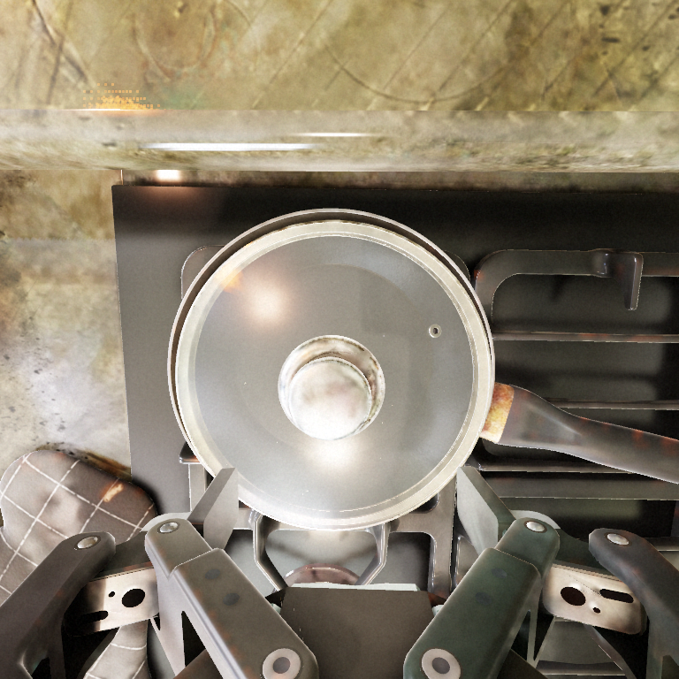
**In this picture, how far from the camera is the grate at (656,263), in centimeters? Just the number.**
29.3

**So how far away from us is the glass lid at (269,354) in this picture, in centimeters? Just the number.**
21.8

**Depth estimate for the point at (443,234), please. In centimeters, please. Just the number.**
31.6

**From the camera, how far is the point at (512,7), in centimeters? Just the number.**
14.3

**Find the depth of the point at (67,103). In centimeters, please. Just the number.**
15.0

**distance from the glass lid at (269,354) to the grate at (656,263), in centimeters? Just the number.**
30.1

